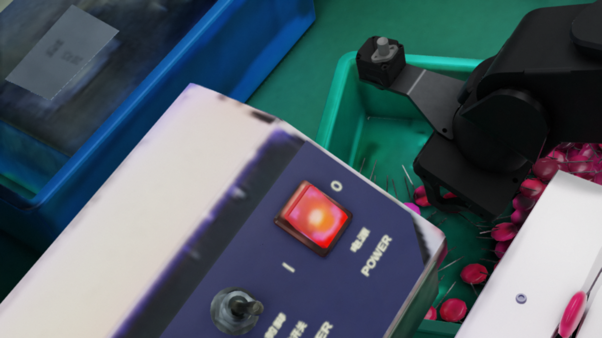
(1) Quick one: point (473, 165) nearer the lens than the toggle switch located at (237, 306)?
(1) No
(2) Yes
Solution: 1
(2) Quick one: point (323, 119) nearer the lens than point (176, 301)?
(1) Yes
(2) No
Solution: 2
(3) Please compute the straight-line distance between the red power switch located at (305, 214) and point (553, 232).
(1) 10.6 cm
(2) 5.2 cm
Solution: 1
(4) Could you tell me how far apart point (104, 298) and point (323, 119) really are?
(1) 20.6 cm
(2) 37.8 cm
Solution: 2
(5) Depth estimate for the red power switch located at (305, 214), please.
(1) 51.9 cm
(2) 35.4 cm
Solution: 2
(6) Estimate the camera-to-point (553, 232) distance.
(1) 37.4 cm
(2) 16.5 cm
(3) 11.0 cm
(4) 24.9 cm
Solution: 1
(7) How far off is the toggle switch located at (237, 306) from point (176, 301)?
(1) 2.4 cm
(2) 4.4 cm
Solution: 1
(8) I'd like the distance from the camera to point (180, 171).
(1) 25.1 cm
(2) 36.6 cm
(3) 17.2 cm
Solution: 2
